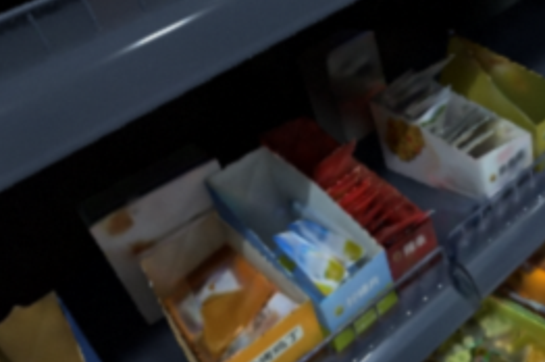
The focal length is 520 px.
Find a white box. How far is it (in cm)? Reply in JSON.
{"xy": [146, 194], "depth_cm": 58.3}
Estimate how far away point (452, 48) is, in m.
0.76
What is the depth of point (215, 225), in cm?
61.9
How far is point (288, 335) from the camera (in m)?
0.49
